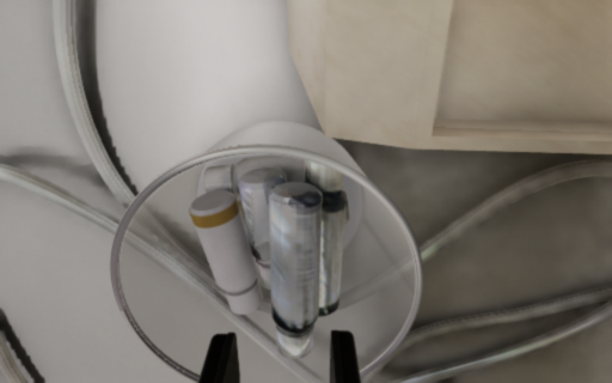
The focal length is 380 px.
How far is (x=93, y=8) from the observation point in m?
0.169

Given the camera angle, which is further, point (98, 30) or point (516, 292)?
point (516, 292)

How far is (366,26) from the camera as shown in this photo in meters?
0.137

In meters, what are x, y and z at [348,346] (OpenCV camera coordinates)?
(0.011, 0.042, 0.101)

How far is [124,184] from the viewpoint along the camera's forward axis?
19.9 centimetres

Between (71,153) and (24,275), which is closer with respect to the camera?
(71,153)

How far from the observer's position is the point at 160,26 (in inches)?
6.78

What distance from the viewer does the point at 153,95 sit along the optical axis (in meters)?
0.185

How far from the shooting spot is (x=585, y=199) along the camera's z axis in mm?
210

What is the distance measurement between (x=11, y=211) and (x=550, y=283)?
0.320 metres

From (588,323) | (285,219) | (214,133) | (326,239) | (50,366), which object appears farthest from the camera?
(50,366)

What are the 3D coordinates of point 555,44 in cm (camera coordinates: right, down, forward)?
(10.4, -6.1, 15.7)

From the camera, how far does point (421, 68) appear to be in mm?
139

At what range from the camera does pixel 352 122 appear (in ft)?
0.508

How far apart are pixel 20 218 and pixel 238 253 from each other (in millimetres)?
137

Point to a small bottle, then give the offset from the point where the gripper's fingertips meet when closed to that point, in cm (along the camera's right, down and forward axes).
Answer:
(212, 211), offset (-3.3, -4.1, 4.7)

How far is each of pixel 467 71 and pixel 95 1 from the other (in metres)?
0.167
